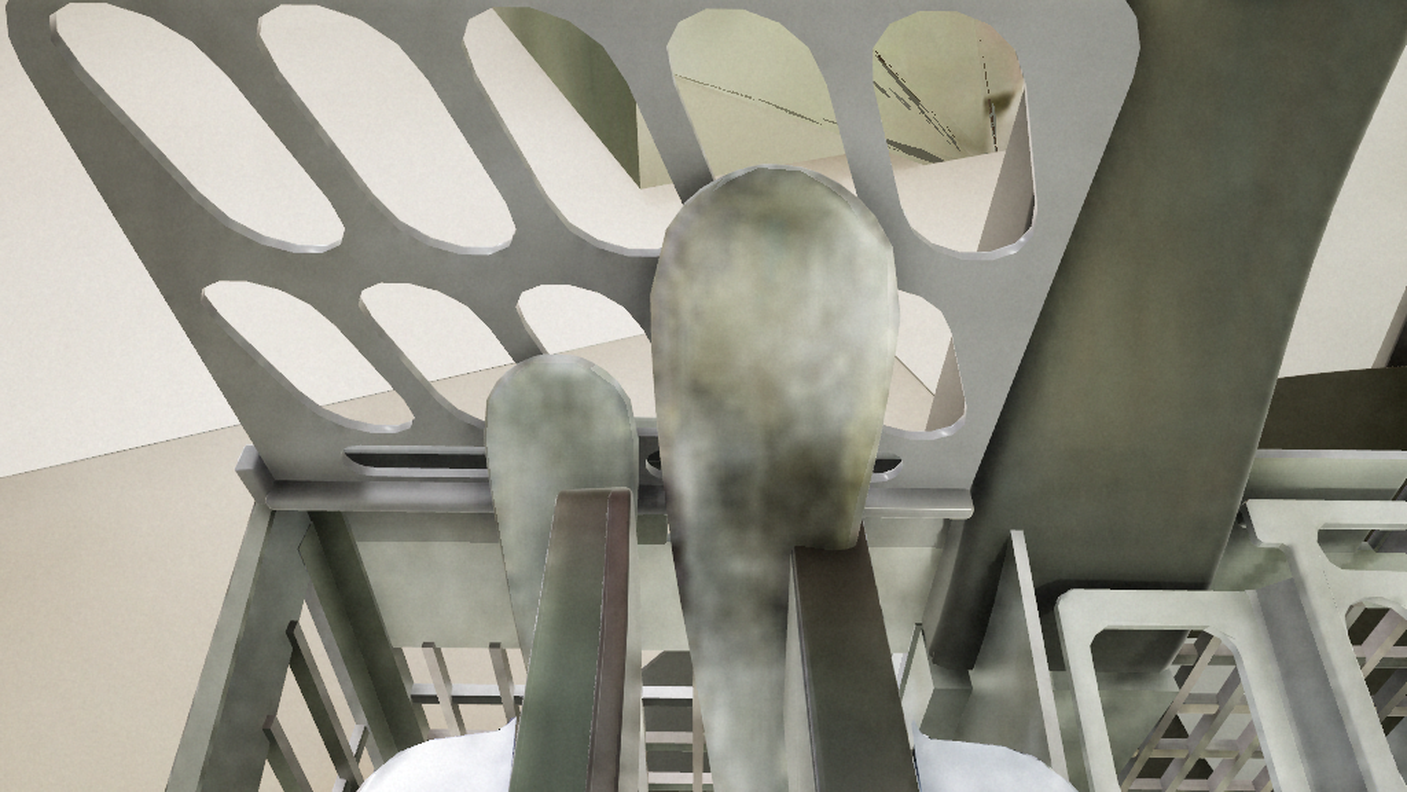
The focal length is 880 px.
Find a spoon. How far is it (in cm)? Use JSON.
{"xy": [820, 285], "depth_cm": 6.5}
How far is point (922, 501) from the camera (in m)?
0.11
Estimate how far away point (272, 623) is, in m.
0.11
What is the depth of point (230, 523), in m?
1.30
